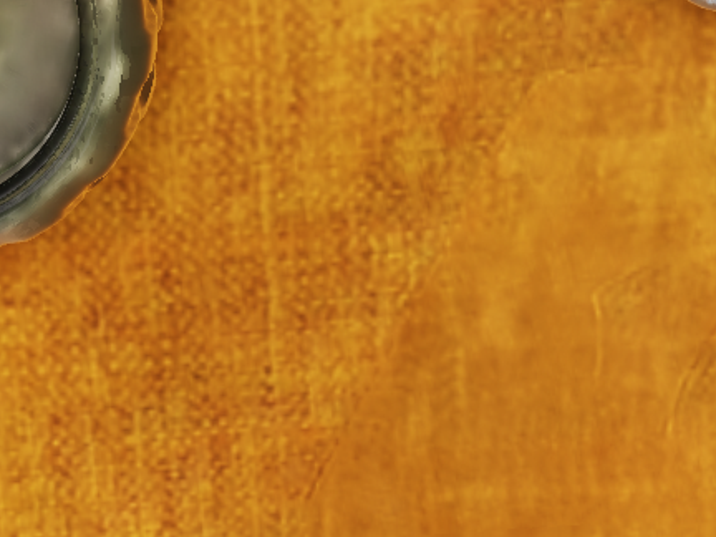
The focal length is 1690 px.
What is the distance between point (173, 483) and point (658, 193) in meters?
0.082

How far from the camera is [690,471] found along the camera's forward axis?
25.2 cm

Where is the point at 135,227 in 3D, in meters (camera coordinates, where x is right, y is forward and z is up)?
(-0.032, 0.241, 0.006)

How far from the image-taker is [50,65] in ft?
0.698

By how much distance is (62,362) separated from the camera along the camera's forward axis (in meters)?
0.244

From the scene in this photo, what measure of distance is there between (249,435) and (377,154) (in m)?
0.045

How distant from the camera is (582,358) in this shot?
248mm

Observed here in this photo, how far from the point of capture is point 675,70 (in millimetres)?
241

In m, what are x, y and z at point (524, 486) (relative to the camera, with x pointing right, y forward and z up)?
(0.025, 0.251, -0.032)

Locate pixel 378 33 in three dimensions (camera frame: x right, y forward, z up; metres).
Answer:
(0.003, 0.238, 0.033)

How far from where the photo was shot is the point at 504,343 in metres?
0.247

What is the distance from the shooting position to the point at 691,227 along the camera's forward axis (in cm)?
24.5

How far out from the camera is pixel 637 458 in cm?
25.1

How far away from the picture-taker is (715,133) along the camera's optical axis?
0.243 metres
